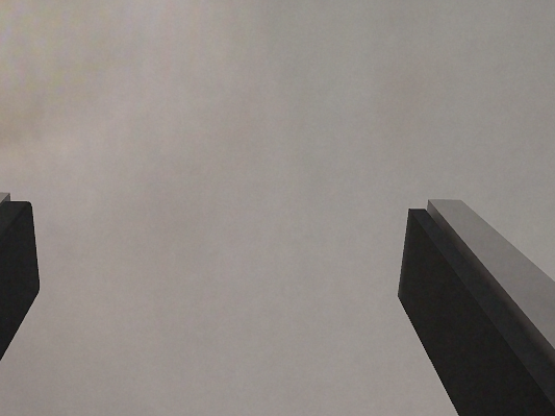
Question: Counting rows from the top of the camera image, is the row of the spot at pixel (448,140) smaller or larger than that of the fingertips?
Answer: smaller

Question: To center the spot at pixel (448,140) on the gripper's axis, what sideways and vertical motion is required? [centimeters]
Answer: right: 7.6 / down: 2.3

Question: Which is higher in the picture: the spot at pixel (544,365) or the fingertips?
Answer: the fingertips

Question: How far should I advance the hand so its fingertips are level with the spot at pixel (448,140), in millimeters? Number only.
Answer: 141

